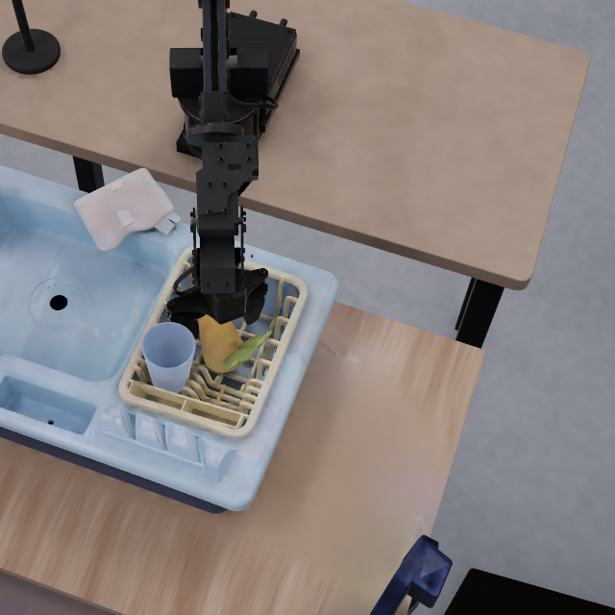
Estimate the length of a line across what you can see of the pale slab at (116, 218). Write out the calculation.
Real span ≈ 8.7 cm
Endpoints: (89, 233), (166, 194)
Apparent span = √((166 − 89)² + (233 − 194)²) = 86 px
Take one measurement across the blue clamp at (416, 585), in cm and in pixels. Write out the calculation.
Real span ≈ 4.3 cm
Endpoints: (394, 572), (437, 598)
Apparent span = √((437 − 394)² + (598 − 572)²) = 50 px
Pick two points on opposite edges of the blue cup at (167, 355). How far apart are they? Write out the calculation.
Real span ≈ 4.8 cm
Endpoints: (141, 349), (191, 361)
Apparent span = √((191 − 141)² + (361 − 349)²) = 51 px
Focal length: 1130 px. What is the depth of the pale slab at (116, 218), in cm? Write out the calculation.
Distance = focal length × real span ÷ apparent span = 1130 × 8.7 ÷ 86 = 114.3 cm
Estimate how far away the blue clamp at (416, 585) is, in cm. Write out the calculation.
Distance = focal length × real span ÷ apparent span = 1130 × 4.3 ÷ 50 = 97.2 cm
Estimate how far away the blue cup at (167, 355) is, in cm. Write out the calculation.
Distance = focal length × real span ÷ apparent span = 1130 × 4.8 ÷ 51 = 106.4 cm
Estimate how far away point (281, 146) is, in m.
1.36
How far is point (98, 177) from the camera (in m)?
2.02
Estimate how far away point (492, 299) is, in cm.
139.9
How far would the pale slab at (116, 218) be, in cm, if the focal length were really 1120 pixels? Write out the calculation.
Distance = focal length × real span ÷ apparent span = 1120 × 8.7 ÷ 86 = 113.3 cm
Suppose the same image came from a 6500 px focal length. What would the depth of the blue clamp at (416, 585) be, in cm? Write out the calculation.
Distance = focal length × real span ÷ apparent span = 6500 × 4.3 ÷ 50 = 559.0 cm
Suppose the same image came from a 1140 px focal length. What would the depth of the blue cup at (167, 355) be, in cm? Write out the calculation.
Distance = focal length × real span ÷ apparent span = 1140 × 4.8 ÷ 51 = 107.3 cm
